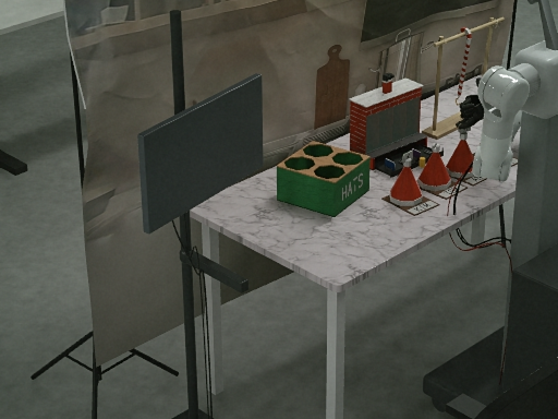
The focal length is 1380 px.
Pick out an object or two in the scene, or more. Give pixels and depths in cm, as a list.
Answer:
- white lid [381,96]: 475.9 cm
- wooden rack [443,130]: 502.2 cm
- candy cane [460,87]: 502.3 cm
- hat carton [328,180]: 443.0 cm
- kim mat [423,204]: 454.4 cm

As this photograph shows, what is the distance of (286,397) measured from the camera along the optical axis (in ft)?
15.963

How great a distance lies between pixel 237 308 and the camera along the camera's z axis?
5384 mm

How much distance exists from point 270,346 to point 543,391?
2.169 meters

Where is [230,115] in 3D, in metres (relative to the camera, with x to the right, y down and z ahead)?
(-0.139, -0.270, 3.967)

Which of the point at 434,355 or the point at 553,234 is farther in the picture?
the point at 434,355

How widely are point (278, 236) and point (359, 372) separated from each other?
33.50 inches

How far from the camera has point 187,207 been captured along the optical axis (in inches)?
154.58

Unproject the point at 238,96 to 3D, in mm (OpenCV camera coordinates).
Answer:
(-117, -324, 3972)

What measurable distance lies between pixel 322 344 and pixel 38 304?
3.733 feet

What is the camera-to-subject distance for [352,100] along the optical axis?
4731 mm

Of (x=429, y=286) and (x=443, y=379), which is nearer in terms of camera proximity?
(x=443, y=379)

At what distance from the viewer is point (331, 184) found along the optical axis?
4430mm

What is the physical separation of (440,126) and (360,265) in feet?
3.375

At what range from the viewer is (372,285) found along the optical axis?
217.58 inches

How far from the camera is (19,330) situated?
5.260 m

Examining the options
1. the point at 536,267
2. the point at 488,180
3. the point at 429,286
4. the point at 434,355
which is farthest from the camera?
the point at 429,286

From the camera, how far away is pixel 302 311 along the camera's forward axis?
17.584 feet
